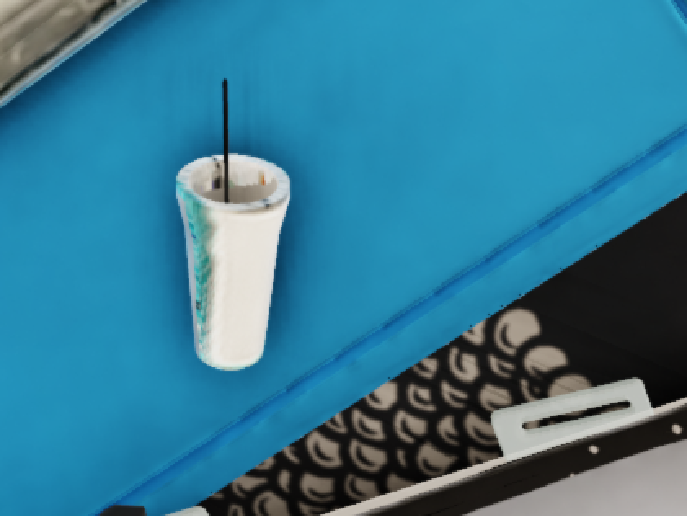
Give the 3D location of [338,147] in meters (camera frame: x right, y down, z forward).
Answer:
(-0.001, -0.012, 0.151)

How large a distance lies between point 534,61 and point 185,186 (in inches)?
1.52

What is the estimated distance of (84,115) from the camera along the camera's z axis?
0.491 feet

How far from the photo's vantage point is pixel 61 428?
0.548 ft

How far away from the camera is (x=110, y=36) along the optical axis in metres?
0.146

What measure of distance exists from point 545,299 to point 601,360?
10 millimetres

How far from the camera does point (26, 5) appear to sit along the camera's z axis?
5.36 inches

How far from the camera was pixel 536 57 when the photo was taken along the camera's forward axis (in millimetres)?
146

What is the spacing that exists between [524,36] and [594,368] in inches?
1.65

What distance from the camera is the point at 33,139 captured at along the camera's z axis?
5.94 inches

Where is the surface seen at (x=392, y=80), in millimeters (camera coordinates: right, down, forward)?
(5, -19, 147)

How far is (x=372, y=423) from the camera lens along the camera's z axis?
0.168 m

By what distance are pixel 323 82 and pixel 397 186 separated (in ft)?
0.047

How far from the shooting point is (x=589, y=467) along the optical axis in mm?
153

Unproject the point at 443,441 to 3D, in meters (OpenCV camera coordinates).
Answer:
(0.012, 0.022, 0.169)

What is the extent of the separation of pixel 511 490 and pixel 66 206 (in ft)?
0.192

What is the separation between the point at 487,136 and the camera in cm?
15.0
